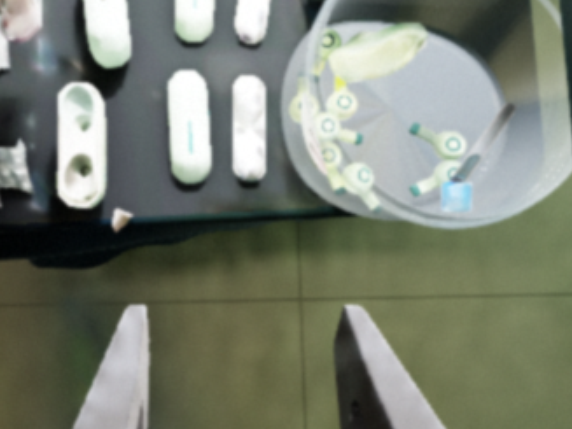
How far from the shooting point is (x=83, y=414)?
0.301ft

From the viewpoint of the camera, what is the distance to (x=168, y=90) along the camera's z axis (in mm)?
334

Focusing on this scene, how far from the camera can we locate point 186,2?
33.1cm

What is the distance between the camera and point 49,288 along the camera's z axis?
585 mm

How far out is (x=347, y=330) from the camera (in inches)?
4.65
